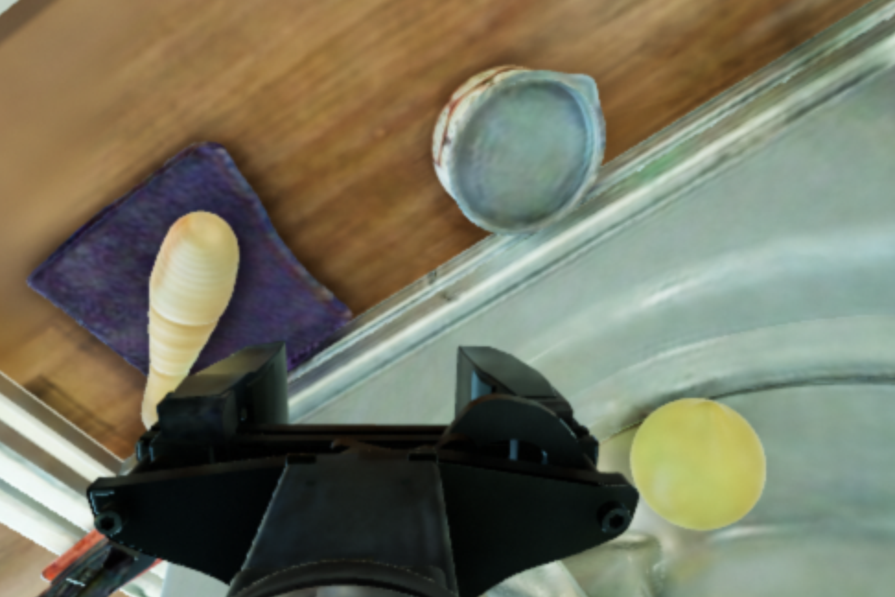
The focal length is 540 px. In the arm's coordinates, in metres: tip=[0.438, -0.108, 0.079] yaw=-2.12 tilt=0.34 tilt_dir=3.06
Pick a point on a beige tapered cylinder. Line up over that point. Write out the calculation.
Beige tapered cylinder: pixel (185, 280)
Going straight down, the gripper lands at: (341, 242)
Offset right in the picture ≈ -0.065 m
Offset up in the picture ≈ 0.006 m (as if seen from straight overhead; perspective puts the point's pixel below the landing spot)
Picture right, in the arm's axes = (cos(yaw), sin(yaw)) = (cos(-2.12), sin(-2.12)) = (-0.522, -0.853)
Picture up, in the arm's axes = (-sin(yaw), cos(yaw)) = (0.853, -0.522)
Move = offset right · picture right + offset up · picture up = -0.065 · (-0.522, -0.853) + 0.006 · (0.853, -0.522) = (0.039, 0.052) m
Goal = tip + move = (0.438, -0.108) + (0.039, 0.052) = (0.477, -0.056) m
Length of the move = √(0.039² + 0.052²) = 0.065 m
Lined up already (within 0.02 m)? 0.065 ≥ 0.02, so no
